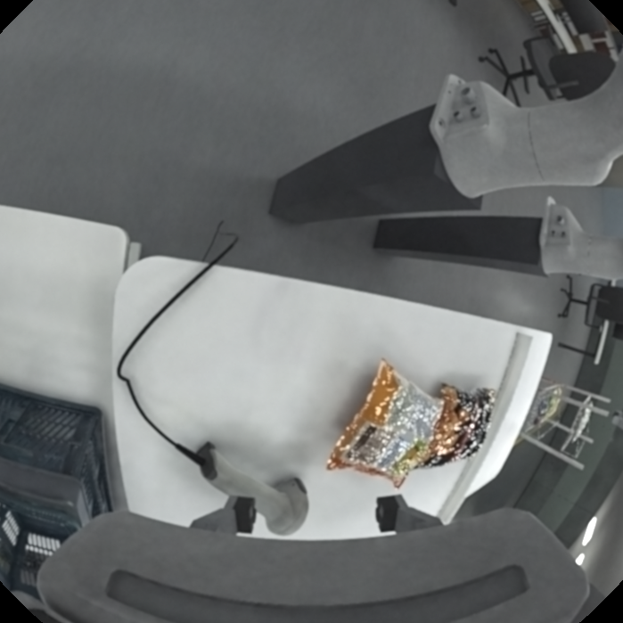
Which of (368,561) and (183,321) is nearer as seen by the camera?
(368,561)

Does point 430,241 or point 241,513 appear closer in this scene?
point 241,513

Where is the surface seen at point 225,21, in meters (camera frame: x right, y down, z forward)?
(-0.356, -1.188, 0.697)

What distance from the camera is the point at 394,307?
0.359m

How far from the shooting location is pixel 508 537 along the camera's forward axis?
70 millimetres

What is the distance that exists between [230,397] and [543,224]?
2.705ft

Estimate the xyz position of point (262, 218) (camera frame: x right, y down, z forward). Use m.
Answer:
(-0.179, -0.339, 0.997)

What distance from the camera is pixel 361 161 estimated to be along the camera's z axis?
514mm

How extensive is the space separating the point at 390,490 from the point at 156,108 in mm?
1301

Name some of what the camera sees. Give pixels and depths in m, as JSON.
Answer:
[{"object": "dark blue crate", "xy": [64, 471], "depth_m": 0.153}, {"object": "orange snack bag", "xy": [397, 437], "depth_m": 0.328}, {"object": "black snack bag", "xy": [454, 444], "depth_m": 0.436}, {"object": "white divider strip", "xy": [475, 464], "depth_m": 0.605}, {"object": "light grey scanner", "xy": [286, 504], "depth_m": 0.276}]

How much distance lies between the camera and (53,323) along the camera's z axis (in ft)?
0.715

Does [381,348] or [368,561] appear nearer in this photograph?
[368,561]

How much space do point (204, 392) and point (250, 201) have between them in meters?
0.849

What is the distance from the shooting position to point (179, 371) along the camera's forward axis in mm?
254

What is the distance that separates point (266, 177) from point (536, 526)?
1.102 meters

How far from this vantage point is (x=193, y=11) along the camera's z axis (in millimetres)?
623

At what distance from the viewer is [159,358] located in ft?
0.795

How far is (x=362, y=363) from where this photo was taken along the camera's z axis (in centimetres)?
35.5
